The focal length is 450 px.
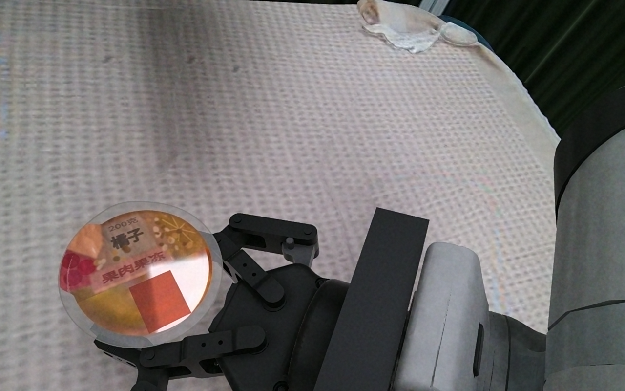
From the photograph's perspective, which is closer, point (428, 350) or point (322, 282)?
point (428, 350)

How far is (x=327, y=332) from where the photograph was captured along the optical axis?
218 millimetres

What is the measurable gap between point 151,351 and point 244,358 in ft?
0.167

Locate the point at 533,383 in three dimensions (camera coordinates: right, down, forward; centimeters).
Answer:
(9.3, 7.9, 18.8)

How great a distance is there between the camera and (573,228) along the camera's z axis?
16.8cm

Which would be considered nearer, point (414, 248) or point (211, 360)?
point (414, 248)

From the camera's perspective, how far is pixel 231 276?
29.2cm

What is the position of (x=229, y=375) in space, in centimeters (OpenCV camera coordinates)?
(-4.4, 9.4, 23.5)

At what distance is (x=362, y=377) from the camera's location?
164 mm

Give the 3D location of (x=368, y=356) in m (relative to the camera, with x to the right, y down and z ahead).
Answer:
(0.021, 0.060, 0.169)

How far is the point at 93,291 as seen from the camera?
243 millimetres

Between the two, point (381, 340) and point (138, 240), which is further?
point (138, 240)

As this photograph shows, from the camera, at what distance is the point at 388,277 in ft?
0.619

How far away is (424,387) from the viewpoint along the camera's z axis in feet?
0.506

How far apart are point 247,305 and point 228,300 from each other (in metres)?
0.012

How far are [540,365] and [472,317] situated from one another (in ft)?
0.152

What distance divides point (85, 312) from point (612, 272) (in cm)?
23.7

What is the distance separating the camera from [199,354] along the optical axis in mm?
236

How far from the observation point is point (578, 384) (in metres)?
0.134

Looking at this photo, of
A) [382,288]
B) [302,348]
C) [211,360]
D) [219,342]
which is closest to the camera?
[382,288]

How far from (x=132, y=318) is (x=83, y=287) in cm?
3.2

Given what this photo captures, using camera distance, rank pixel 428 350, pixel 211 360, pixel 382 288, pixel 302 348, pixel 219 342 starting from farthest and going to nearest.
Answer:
pixel 211 360, pixel 219 342, pixel 302 348, pixel 382 288, pixel 428 350

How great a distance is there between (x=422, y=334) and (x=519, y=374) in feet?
0.206
